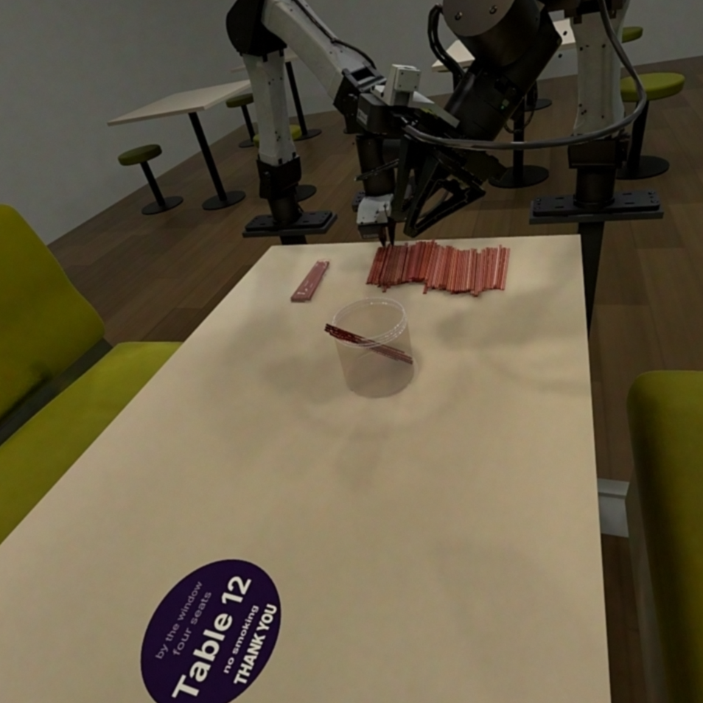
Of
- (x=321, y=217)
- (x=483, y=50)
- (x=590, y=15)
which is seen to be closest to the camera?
(x=483, y=50)

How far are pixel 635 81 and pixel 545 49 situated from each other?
0.252ft

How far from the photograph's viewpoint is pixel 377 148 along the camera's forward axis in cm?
77.7

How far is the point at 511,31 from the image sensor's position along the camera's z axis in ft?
1.156

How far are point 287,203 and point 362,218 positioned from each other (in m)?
0.301

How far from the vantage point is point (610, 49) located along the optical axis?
0.627m

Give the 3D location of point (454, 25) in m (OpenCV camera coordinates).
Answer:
(0.076, -0.242, 0.354)

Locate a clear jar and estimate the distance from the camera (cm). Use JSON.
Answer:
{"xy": [387, 372], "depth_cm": 56.4}

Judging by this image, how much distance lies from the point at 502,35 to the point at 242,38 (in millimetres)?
611

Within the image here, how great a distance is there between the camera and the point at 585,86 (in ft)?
2.241

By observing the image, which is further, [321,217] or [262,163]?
[321,217]

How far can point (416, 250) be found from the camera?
33.77 inches

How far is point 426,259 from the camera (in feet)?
2.702

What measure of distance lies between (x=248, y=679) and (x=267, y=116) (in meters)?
0.883

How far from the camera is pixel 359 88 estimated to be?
28.32 inches

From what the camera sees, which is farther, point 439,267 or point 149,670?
point 439,267

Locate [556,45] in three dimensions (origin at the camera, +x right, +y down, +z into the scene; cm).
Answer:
(17.3, -25.8, 40.4)

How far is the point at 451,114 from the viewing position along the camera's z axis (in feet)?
1.419
